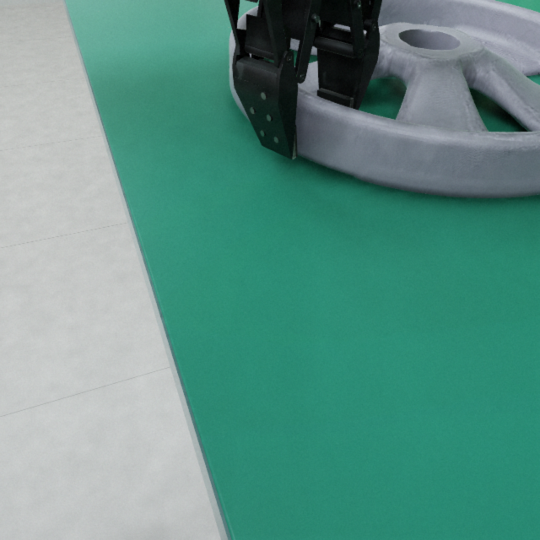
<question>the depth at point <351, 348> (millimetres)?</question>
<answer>198 mm.</answer>
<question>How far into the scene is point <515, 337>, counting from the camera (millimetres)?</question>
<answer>205 mm.</answer>
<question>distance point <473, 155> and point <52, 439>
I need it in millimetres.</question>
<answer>1069 mm.</answer>
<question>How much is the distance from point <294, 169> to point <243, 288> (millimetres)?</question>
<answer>105 mm.</answer>
